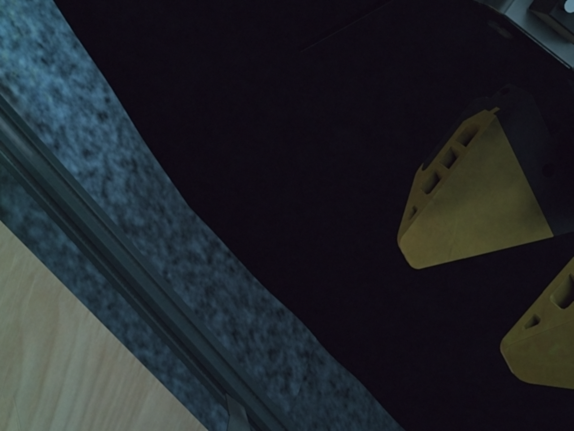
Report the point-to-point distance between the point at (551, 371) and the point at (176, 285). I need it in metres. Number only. 1.24
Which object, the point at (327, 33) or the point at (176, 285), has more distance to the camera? point at (176, 285)
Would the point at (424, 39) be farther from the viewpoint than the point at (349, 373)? no
